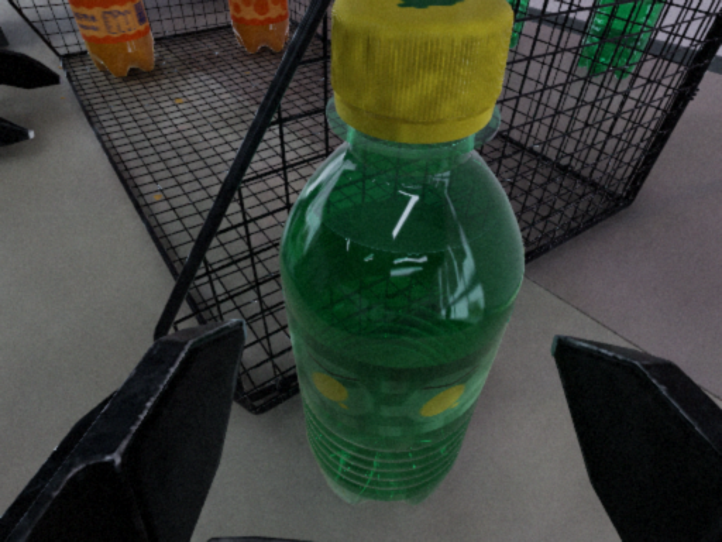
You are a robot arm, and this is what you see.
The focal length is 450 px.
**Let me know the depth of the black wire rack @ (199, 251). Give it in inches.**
4.7 inches

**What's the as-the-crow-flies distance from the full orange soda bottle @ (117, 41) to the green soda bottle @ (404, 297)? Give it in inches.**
18.1 inches

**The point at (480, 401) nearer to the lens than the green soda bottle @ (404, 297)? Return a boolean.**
false

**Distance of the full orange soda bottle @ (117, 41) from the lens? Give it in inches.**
16.3 inches

